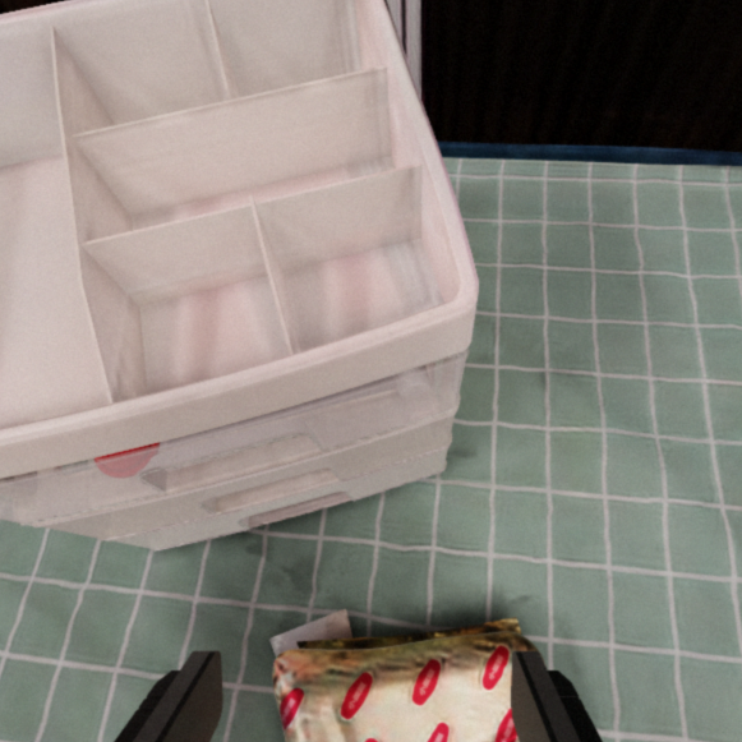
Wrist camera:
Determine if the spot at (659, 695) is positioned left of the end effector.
No
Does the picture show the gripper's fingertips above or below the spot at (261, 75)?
Below
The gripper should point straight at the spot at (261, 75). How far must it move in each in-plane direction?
Left: 0.053 m and up: 0.219 m
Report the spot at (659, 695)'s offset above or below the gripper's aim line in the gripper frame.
Down: 0.116 m
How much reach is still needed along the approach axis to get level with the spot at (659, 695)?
Approx. 0.142 m
